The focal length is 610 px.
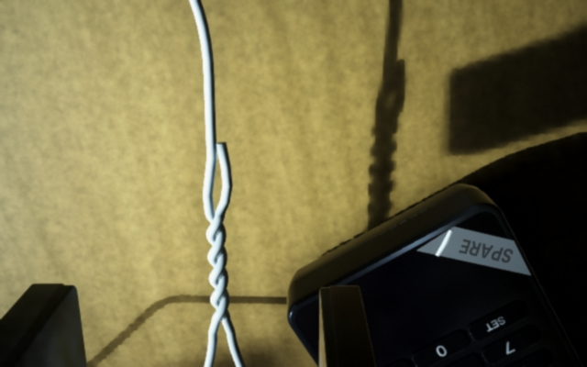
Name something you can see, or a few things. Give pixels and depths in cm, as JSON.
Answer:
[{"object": "white wire", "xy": [218, 297], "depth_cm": 13.2}]

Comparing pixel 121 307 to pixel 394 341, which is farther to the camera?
pixel 121 307

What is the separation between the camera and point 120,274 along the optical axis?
0.166m

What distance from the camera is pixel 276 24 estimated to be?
0.476 feet

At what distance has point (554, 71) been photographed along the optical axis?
149 mm

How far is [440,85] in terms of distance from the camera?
0.491 feet

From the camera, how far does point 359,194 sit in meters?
0.159

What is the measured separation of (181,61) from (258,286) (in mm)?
63

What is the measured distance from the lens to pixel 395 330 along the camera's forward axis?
0.142 metres

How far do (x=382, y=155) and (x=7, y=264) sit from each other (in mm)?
104

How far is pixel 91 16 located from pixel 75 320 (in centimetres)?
7.8

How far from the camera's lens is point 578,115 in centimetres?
15.2

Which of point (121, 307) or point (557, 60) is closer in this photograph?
point (557, 60)

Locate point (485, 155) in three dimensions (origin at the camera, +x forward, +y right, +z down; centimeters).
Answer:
(15.5, 4.9, -0.7)

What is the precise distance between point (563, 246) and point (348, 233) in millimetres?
57

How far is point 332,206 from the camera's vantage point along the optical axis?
16.0 centimetres

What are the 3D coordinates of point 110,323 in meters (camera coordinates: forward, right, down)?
(0.171, -0.051, 0.039)
